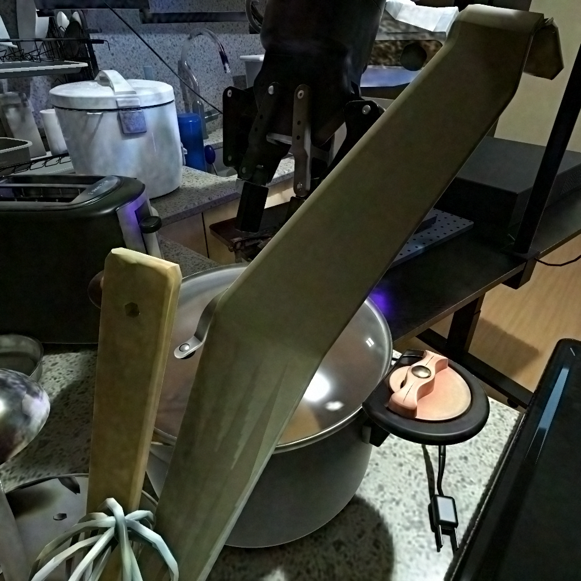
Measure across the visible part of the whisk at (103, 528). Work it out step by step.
Actual size ≈ 2.2 cm
Edges: (103, 501), (103, 569)
Size in pixels = 569 - 501 = 68 px
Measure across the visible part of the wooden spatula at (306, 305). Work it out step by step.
Actual size ≈ 20.3 cm
Edges: (156, 520), (513, 9)
Size in pixels = √((513 - 156)² + (520 - 9)²) = 623 px
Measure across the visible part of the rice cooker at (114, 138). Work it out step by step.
Actual size ≈ 26.0 cm
Edges: (69, 154), (177, 118)
Size in pixels = √((177 - 69)² + (154 - 118)²) = 114 px
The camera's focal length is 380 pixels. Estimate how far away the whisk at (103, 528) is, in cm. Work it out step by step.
Depth = focal length × actual size / size in pixels = 380 × 2.2 / 68 = 12.3 cm
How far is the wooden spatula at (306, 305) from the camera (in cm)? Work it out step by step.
Depth = focal length × actual size / size in pixels = 380 × 20.3 / 623 = 12.4 cm
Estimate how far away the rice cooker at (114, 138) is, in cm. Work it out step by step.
Depth = focal length × actual size / size in pixels = 380 × 26.0 / 114 = 86.7 cm
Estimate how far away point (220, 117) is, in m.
1.63
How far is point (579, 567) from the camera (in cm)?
25.2
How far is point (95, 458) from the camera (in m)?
0.15
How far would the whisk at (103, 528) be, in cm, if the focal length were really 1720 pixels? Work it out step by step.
Depth = focal length × actual size / size in pixels = 1720 × 2.2 / 68 = 55.6 cm
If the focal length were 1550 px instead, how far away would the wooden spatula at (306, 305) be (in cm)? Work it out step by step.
Depth = focal length × actual size / size in pixels = 1550 × 20.3 / 623 = 50.5 cm
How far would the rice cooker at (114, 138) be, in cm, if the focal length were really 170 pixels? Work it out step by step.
Depth = focal length × actual size / size in pixels = 170 × 26.0 / 114 = 38.8 cm
